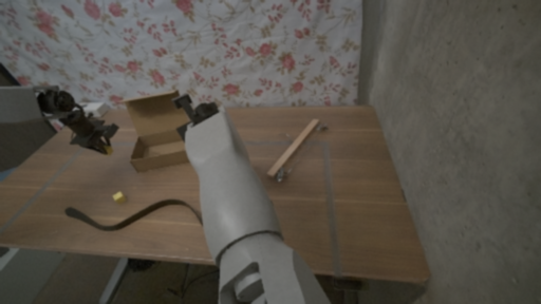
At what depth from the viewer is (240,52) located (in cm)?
100.2

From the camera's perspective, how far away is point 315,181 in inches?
31.62

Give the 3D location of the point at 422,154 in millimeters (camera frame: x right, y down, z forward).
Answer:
(396, 7, 630)

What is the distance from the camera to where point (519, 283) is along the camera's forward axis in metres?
0.342

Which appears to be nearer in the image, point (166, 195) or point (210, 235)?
point (210, 235)

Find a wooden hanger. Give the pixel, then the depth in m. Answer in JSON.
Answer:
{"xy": [312, 127], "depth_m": 0.985}

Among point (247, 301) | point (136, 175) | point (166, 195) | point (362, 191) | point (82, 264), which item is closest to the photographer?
point (247, 301)

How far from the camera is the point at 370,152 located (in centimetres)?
87.4

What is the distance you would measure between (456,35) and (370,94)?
646 millimetres

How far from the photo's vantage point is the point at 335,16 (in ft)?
2.926

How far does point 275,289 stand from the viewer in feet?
0.772

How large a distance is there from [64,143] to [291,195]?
41.67 inches

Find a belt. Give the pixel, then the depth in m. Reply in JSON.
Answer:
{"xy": [170, 202], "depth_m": 0.776}

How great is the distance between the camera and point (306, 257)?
62.7 centimetres

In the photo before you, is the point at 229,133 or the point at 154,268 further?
the point at 154,268

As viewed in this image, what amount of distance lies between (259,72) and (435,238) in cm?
85.9

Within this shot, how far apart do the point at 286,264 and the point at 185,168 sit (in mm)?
729

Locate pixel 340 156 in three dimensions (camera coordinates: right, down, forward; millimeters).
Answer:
(254, 17, 872)

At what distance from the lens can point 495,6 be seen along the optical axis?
1.310ft

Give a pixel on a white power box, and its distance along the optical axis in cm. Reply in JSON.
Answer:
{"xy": [97, 108], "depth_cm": 119.3}
